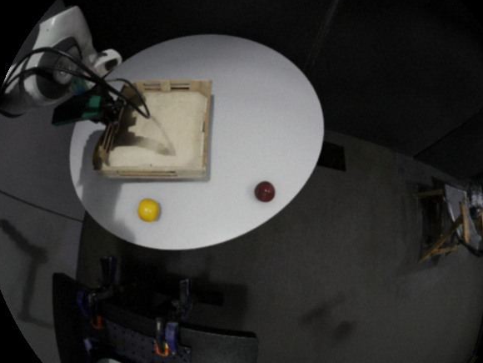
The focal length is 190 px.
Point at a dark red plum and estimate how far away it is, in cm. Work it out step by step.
Position in the image: (266, 189)
Edge pixels: (254, 191), (275, 191)
Span in pixels = 275 − 254 = 21 px
Real span ≈ 5.4 cm
Distance = focal length × real span ÷ span in pixels = 190 × 5.4 ÷ 21 = 48.9 cm
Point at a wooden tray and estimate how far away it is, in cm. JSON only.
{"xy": [176, 118], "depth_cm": 47.5}
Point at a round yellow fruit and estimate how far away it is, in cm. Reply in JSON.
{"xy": [146, 207], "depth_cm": 40.2}
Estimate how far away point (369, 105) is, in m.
1.17
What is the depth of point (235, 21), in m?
0.72
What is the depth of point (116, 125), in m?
0.40
